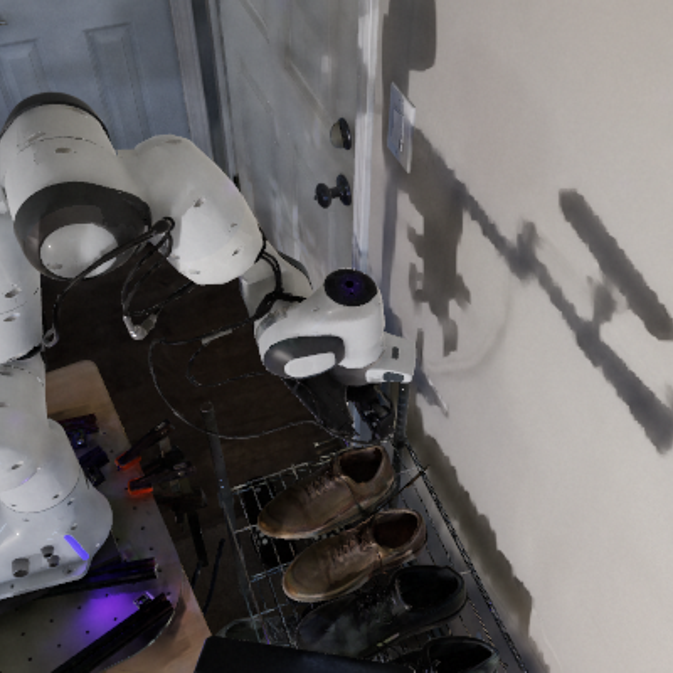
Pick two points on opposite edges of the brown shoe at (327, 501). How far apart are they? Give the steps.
Physical span ≈ 25.9 cm
Endpoints: (275, 536), (390, 461)
Apparent span = √((390 - 275)² + (536 - 461)²) = 137 px
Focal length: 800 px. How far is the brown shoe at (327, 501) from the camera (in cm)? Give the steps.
Depth = focal length × physical span / apparent span = 800 × 25.9 / 137 = 151.2 cm
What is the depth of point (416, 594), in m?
1.447
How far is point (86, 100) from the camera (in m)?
2.389
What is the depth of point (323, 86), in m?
1.609
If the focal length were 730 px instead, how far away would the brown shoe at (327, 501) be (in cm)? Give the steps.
Depth = focal length × physical span / apparent span = 730 × 25.9 / 137 = 138.0 cm
